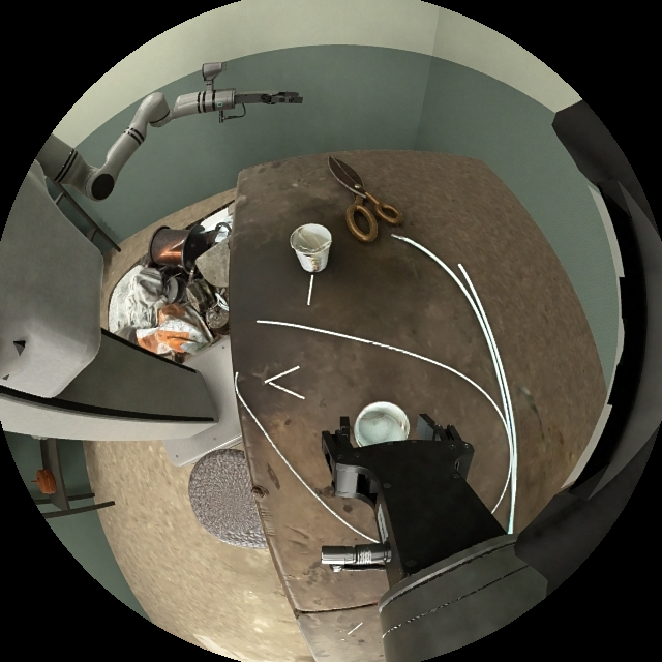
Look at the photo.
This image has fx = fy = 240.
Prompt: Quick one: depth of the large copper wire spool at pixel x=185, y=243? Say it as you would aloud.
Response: Ninety-four centimetres.

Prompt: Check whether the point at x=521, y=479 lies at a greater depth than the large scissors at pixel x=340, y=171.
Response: No.

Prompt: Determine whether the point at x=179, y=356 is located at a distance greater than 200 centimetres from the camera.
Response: No.

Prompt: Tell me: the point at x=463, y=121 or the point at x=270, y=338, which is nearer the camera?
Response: The point at x=270, y=338.

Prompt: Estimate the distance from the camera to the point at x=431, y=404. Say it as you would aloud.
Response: Twenty-five centimetres.

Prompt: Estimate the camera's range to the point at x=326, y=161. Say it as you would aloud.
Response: Forty-two centimetres.

